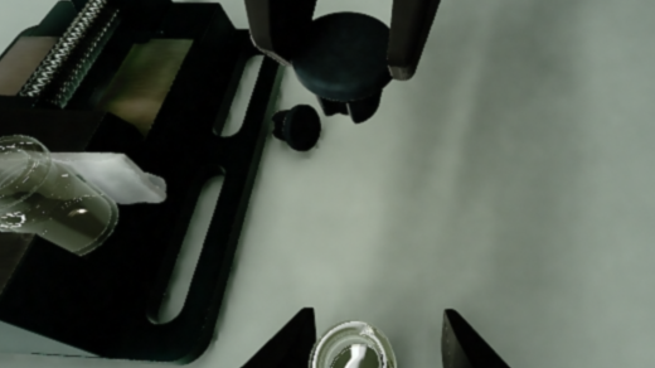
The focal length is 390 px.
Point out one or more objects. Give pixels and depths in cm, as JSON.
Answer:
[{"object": "black stopper", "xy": [345, 39], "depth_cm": 6.6}, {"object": "glass vial", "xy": [349, 353], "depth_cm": 11.7}, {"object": "white padding strip", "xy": [127, 182], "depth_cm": 11.6}]

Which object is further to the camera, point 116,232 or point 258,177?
point 258,177

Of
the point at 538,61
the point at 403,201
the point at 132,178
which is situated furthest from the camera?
the point at 538,61

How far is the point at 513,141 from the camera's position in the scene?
15.1cm

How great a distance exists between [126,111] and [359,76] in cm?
11.6

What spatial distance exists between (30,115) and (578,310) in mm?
177

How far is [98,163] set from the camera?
0.108 metres

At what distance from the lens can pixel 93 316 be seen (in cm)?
11.8

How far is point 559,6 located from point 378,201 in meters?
0.156

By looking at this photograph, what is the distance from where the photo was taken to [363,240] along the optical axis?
138mm

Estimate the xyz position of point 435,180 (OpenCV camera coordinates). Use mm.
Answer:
(43, -1, 147)

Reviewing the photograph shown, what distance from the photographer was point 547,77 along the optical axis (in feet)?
0.550

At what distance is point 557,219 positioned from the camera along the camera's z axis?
0.131 m

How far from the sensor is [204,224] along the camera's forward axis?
0.150 m

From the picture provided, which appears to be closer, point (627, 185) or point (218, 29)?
point (627, 185)

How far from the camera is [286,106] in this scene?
17.8cm

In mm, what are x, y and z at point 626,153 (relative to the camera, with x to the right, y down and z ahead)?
(121, -13, 141)

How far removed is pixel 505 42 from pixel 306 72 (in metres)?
0.162
